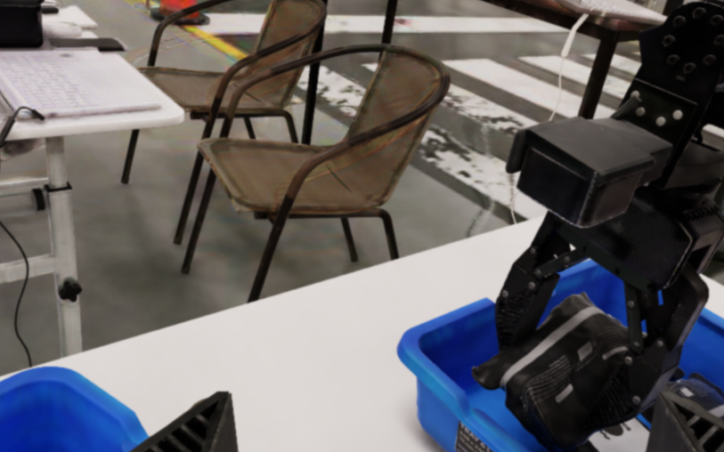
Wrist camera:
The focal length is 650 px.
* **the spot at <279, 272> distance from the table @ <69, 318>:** 807 millimeters
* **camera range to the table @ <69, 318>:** 1331 millimeters
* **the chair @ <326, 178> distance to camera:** 1763 millimeters
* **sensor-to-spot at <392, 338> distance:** 611 millimeters
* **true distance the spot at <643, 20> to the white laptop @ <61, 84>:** 1169 millimeters
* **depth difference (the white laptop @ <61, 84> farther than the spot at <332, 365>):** 624 millimeters
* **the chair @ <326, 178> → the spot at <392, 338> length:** 1182 millimeters
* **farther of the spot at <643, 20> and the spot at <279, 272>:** the spot at <279, 272>
